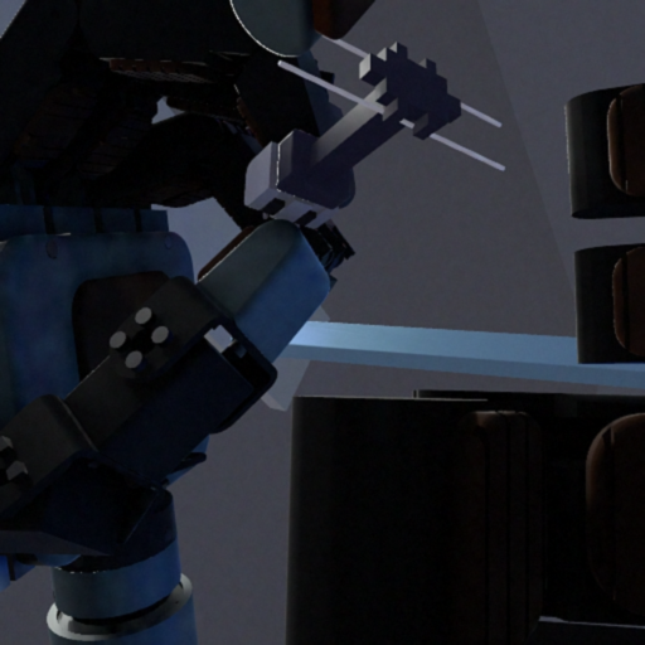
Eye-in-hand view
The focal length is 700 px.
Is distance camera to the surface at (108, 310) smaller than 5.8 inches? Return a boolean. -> false
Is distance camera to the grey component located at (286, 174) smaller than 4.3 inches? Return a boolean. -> false
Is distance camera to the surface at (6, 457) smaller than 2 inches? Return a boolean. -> false
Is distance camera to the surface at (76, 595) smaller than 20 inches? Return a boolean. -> true
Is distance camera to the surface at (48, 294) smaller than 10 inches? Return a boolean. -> true
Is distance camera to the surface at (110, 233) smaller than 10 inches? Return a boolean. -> true
